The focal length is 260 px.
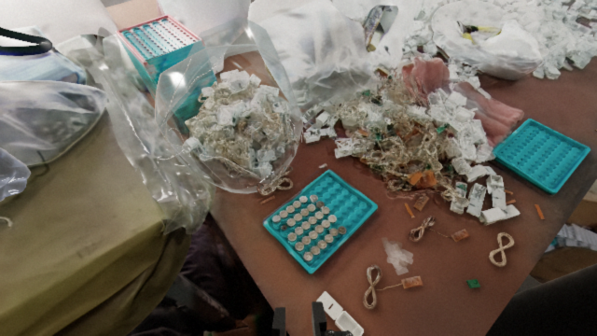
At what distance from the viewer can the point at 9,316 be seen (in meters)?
0.258

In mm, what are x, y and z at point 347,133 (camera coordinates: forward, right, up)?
(435, 82, 57)

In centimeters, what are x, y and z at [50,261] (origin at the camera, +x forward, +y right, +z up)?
(28.7, -27.2, -10.3)

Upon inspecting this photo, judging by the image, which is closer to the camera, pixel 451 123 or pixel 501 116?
pixel 451 123

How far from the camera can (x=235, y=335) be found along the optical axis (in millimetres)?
501

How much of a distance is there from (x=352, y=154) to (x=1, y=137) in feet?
1.595

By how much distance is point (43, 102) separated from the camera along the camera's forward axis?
36.9 centimetres

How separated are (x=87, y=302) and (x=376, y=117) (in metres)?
0.441

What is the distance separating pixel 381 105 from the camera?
414mm

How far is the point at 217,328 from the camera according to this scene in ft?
2.207

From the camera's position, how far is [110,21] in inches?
28.00

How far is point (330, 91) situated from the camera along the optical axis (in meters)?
0.433

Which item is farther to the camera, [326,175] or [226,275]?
[226,275]

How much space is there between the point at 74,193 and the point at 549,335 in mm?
728

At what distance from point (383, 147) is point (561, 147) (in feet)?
0.945

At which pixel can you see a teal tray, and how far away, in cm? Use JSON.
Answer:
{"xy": [547, 146], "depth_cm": 41.4}

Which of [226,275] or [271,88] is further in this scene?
[226,275]

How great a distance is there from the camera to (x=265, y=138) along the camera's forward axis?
0.380 m
